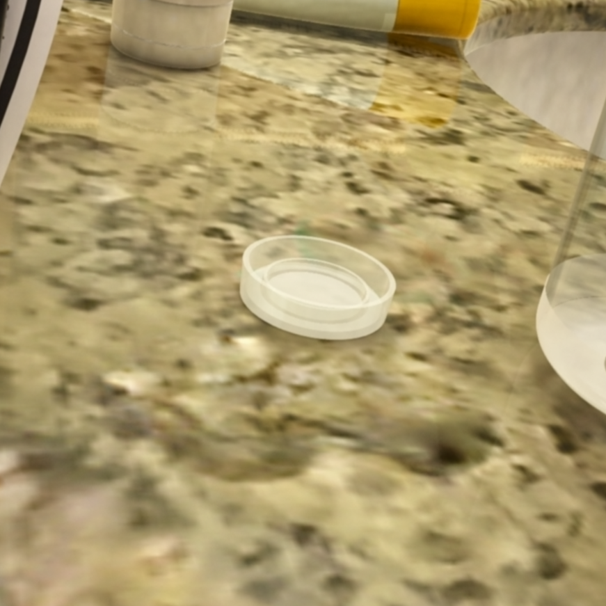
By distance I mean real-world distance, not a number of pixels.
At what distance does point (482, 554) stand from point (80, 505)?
0.061 meters

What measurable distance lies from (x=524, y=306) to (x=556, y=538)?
3.12 inches

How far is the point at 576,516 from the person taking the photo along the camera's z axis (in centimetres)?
18.8

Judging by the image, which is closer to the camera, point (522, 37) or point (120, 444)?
point (120, 444)

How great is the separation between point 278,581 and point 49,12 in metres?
0.107

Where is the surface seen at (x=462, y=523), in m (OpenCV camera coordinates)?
(0.025, 0.035, 0.181)

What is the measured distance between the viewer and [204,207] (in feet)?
0.870

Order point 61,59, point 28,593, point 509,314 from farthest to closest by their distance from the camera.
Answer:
point 61,59
point 509,314
point 28,593

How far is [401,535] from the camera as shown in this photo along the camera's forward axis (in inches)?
6.90

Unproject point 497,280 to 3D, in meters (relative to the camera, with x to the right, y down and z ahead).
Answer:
(0.045, -0.005, 0.261)

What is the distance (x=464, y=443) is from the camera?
0.200 m

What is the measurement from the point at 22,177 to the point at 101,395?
8.7cm

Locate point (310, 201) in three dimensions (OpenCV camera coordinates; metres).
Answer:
(0.002, -0.025, 0.280)

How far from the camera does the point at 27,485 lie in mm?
169

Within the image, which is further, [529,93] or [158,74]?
[529,93]

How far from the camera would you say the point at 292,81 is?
359mm

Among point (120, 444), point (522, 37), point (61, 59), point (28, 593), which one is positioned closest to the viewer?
point (28, 593)

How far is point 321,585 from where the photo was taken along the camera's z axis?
16.2cm

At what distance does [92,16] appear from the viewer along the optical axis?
0.379m

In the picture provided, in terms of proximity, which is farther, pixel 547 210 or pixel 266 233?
pixel 547 210

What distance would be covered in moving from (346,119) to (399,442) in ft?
0.527

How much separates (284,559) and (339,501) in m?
0.017

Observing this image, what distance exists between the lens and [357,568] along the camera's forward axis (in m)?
0.167
